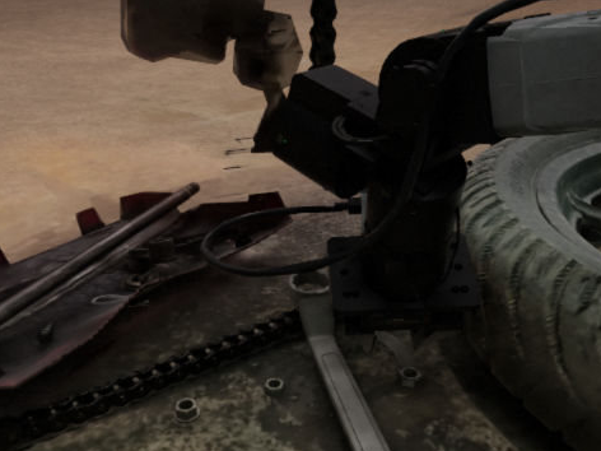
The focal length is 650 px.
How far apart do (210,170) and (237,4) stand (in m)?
0.40

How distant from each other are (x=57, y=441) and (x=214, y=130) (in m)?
0.76

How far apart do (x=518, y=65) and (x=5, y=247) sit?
0.63m

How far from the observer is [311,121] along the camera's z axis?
1.339 feet

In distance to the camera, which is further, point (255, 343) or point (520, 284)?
point (255, 343)

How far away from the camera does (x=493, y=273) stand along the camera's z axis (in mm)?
463

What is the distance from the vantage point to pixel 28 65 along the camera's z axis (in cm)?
174.9

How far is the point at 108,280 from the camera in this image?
63.7cm

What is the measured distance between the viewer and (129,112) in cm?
127.2

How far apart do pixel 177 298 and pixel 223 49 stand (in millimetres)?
243

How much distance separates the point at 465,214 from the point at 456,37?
0.799 ft

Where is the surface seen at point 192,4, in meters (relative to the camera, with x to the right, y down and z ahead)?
(-0.096, -0.197, 0.568)

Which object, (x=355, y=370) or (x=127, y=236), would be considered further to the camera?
(x=127, y=236)

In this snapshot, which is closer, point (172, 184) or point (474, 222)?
point (474, 222)

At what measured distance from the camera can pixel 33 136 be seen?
3.711 ft

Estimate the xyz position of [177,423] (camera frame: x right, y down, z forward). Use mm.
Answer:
(-90, 144, 473)

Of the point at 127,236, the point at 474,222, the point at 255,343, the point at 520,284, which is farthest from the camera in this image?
the point at 127,236

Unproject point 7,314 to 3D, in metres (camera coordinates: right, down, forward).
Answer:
(-0.234, 0.071, 0.511)

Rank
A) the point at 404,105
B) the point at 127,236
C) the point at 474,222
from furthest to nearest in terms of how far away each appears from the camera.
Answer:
the point at 127,236, the point at 474,222, the point at 404,105

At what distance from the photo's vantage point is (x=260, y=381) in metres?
0.52

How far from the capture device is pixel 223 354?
53.4cm

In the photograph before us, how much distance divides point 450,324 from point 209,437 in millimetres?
187

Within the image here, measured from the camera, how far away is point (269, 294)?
24.98 inches
